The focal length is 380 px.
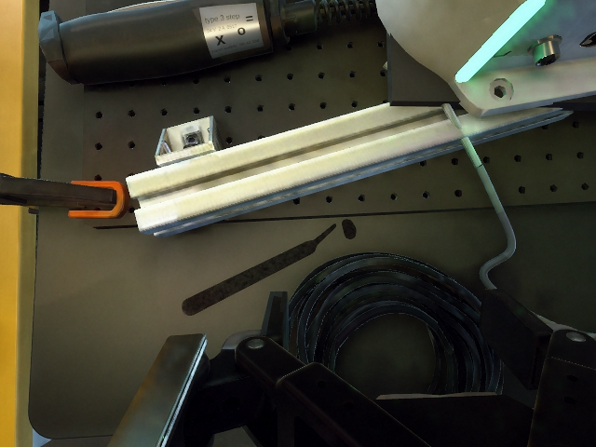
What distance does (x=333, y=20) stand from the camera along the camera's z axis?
1.017ft

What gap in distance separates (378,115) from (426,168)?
0.208 feet

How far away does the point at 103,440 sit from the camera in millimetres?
1150

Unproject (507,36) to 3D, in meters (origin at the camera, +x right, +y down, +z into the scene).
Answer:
(0.112, -0.100, 0.196)

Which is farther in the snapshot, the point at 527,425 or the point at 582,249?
the point at 582,249

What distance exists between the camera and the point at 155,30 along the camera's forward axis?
0.897ft

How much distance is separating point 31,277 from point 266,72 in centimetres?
33.9

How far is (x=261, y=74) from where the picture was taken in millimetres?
306

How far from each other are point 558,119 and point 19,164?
524 mm

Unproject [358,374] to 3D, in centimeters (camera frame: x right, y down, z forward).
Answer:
(4.7, 11.6, 28.7)

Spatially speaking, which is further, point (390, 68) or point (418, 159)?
point (418, 159)

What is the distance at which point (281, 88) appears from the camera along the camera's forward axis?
11.97 inches

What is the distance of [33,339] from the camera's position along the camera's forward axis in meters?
0.301

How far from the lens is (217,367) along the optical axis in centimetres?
11.0

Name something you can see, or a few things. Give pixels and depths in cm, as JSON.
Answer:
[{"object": "black cable coil", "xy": [411, 302], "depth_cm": 27.1}]

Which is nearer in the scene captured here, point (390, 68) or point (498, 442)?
point (498, 442)

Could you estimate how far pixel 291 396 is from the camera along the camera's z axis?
84 mm

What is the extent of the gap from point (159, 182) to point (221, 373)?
18.1 cm
